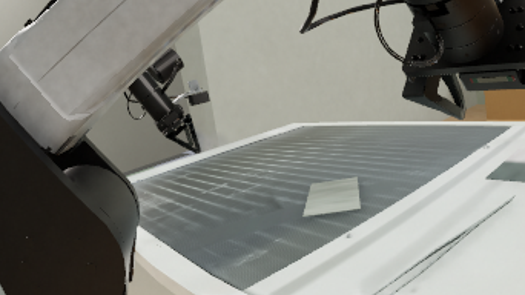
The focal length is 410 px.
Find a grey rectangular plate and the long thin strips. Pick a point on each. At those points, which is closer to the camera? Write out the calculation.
Grey rectangular plate: pixel (316, 200), depth ~ 38.1 cm
Long thin strips: pixel (455, 238), depth ~ 24.7 cm
Compare the depths: 24.7 < 38.1
Closer: long thin strips
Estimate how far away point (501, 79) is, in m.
0.243
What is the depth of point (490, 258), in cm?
21.6
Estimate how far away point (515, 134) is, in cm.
46.6
